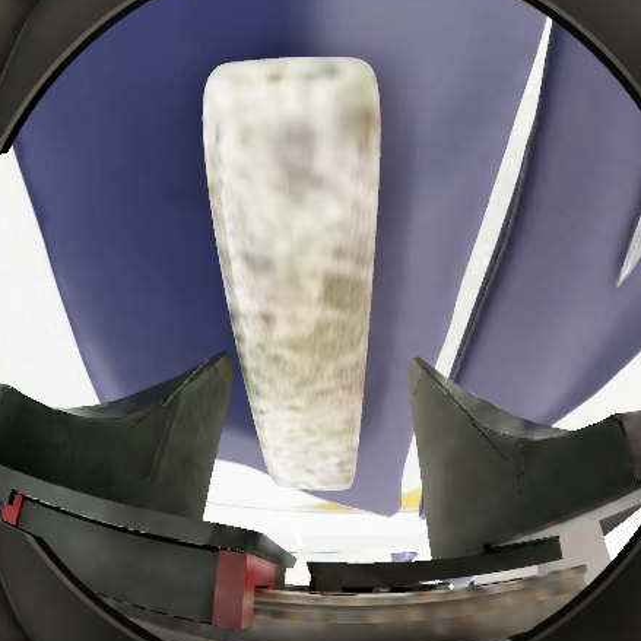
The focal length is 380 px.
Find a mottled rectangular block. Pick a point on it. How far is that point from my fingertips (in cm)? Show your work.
Where the fingertips would meet: at (319, 351), depth ≈ 14.7 cm
Mottled rectangular block: at (288, 123), depth ≈ 9.0 cm
Forward = object depth − fingertip depth = 9.0 − 14.7 = -5.7 cm
Right of the fingertips ≈ -0.6 cm
Down from the fingertips ≈ -6.5 cm
Total distance = √(forward² + right² + down²) = √((-5.7)² + (-0.6)² + (-6.5)²) = 8.7 cm
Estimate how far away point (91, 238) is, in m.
0.149
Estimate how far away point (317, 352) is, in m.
0.139
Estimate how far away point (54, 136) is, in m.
0.118
